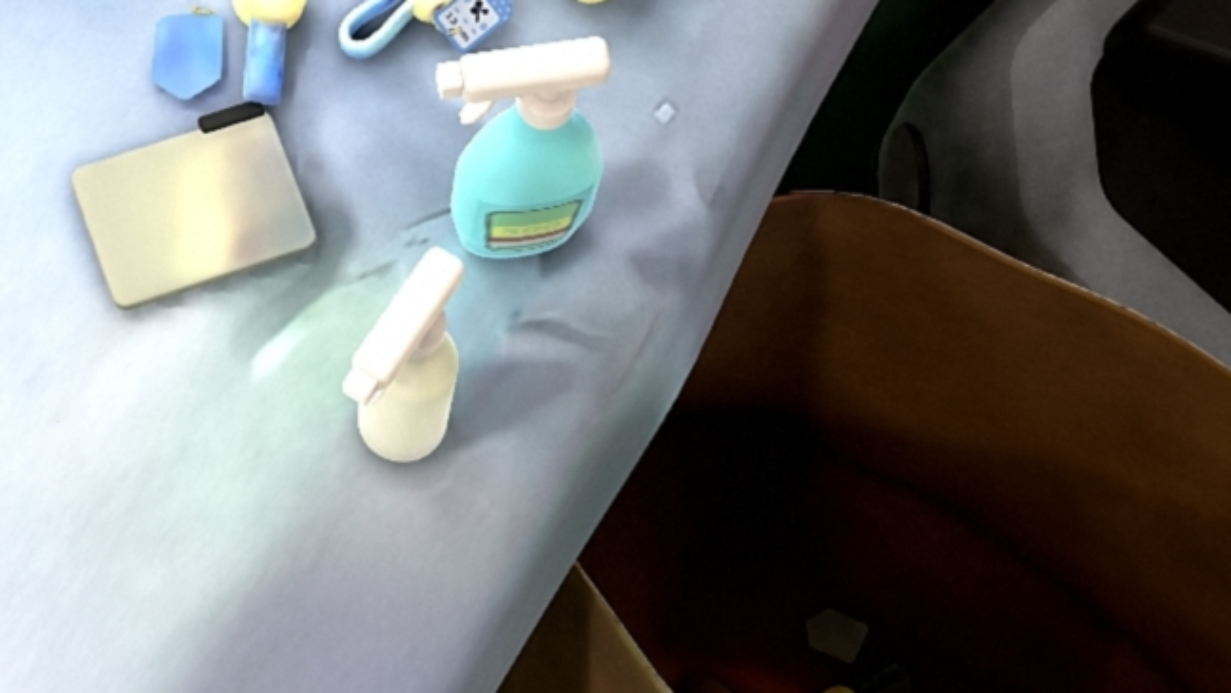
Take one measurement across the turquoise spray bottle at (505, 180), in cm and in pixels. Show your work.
Physical size: about 8.1 cm
Edge pixels: (455, 175), (597, 189)
Size in the image = sqrt((597 - 455)^2 + (189 - 175)^2) = 143 px
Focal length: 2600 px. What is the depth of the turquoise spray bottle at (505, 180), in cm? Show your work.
Depth = focal length * physical size / size in the image = 2600 * 8.1 / 143 = 147.3 cm
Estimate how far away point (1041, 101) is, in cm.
204.4
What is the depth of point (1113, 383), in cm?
184.2
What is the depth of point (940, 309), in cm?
186.2
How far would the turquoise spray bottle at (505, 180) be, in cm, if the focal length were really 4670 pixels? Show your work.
Depth = focal length * physical size / size in the image = 4670 * 8.1 / 143 = 264.5 cm
